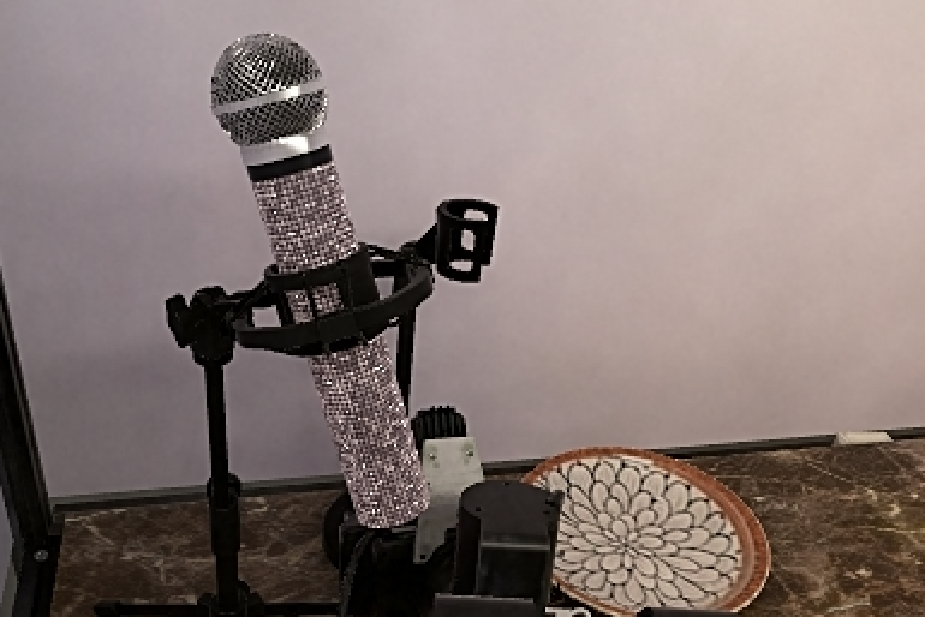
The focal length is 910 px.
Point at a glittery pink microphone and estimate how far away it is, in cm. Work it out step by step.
Location: (291, 111)
Edges: (244, 36), (338, 261)
Span in pixels = sqrt((338 - 244)^2 + (261 - 36)^2) = 244 px
Physical span ≈ 10.1 cm
Distance = focal length * physical span / span in pixels = 910 * 10.1 / 244 = 37.7 cm
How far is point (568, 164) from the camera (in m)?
0.730
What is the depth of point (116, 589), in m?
0.683
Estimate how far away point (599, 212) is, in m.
0.761
